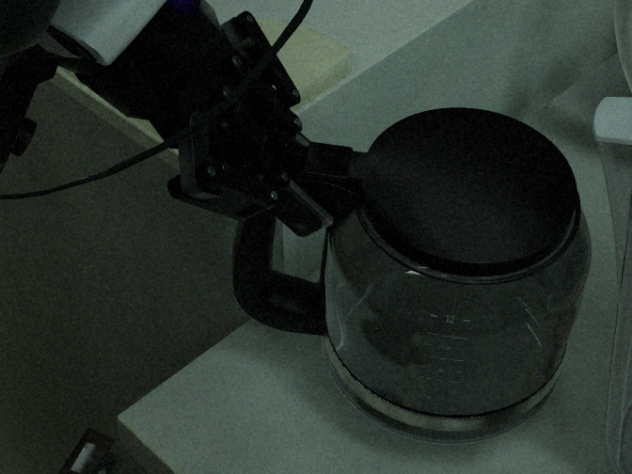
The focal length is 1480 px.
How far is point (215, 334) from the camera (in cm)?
102.2
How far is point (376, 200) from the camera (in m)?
0.79
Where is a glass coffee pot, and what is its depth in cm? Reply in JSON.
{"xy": [412, 263], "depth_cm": 78.4}
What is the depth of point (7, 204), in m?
1.17
